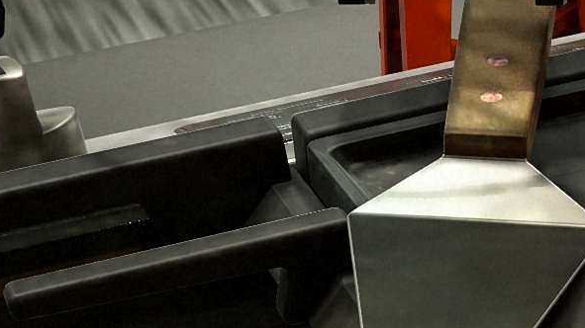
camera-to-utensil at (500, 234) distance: 43.7 centimeters
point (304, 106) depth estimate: 62.6 centimeters
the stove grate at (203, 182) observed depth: 49.9 centimeters
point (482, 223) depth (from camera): 44.5 centimeters
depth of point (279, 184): 50.5 centimeters
